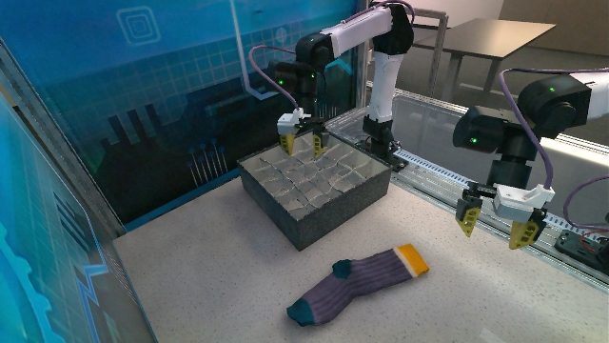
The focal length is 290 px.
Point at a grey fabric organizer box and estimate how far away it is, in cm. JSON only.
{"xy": [304, 229], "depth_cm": 67.0}
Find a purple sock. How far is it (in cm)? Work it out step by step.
Position in the image: (320, 303)
Edges: (342, 260), (360, 296)
Size in the image = sqrt((360 - 342)^2 + (296 - 260)^2) = 40 px
Actual size ≈ 8.4 cm
Distance = focal length * actual size / size in the image = 290 * 8.4 / 40 = 60.9 cm
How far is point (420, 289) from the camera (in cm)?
60.6
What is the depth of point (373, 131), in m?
0.892
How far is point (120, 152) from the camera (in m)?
0.738
